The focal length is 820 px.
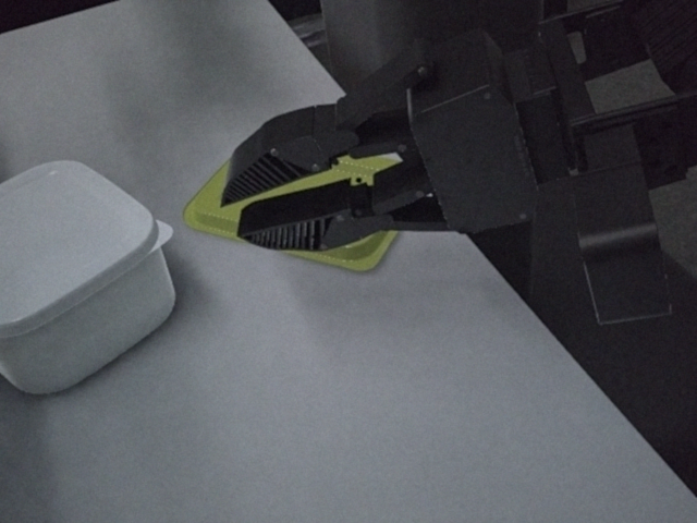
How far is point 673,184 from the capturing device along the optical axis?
1.503 meters

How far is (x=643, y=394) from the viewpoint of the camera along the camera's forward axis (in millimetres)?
883

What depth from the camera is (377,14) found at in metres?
0.604

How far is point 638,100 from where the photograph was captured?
5.618 feet

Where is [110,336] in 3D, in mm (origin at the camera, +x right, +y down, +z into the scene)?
(-131, 41, 454)

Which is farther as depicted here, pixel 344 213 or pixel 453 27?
pixel 453 27

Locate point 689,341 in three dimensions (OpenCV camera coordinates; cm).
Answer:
(38.5, 9.0, 92.8)

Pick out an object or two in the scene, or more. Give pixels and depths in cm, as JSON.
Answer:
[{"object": "white food container", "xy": [127, 316], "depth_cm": 45.7}]

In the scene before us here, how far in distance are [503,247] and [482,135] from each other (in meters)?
0.410

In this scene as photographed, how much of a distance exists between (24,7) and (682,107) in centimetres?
139.1

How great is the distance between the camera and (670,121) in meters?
0.339

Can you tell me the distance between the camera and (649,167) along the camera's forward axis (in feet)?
1.163

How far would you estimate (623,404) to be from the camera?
34.51 inches

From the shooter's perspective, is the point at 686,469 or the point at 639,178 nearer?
the point at 639,178

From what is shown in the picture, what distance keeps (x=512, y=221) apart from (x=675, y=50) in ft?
0.350

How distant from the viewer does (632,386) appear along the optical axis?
89.3 centimetres

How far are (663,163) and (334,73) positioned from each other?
0.452 meters

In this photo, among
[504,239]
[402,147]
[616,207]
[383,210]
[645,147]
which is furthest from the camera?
[504,239]
